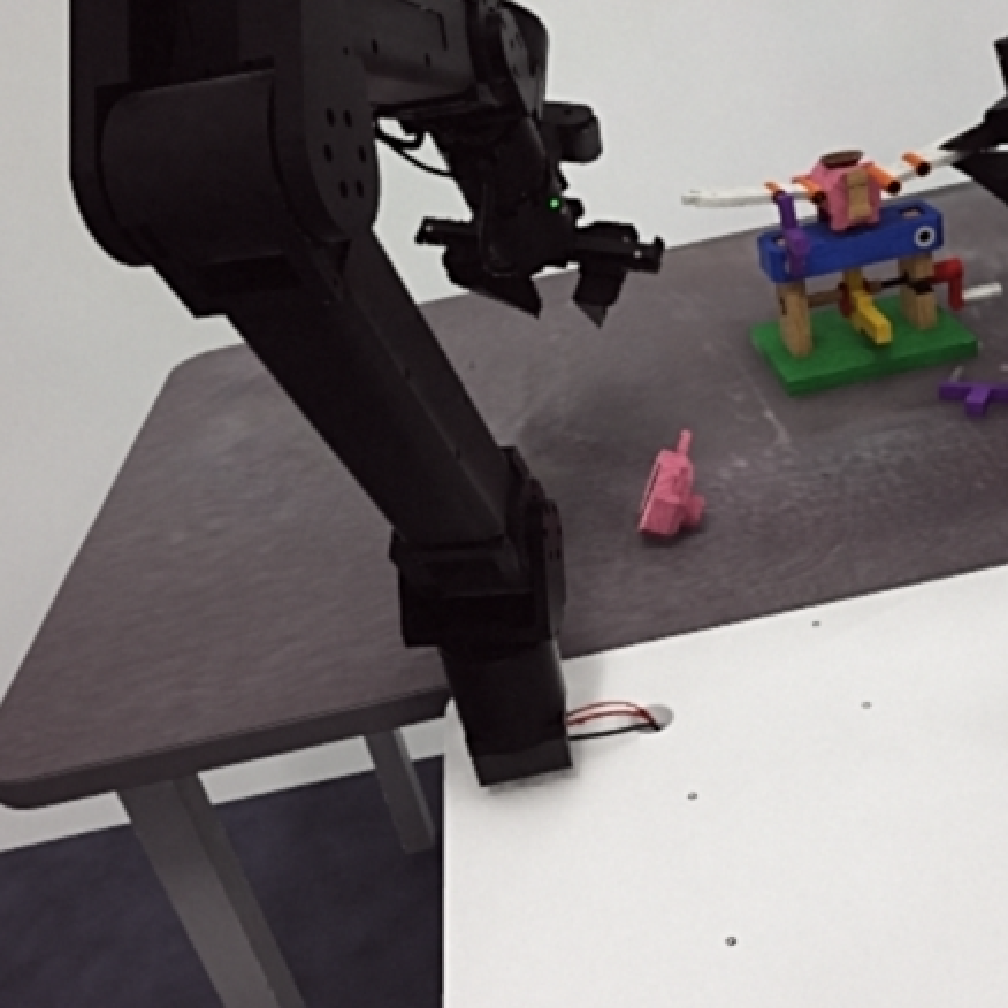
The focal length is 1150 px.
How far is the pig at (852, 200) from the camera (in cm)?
96.3
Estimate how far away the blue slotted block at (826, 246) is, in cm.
94.8
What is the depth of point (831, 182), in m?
0.941
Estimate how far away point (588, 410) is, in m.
1.022
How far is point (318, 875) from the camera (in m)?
1.608
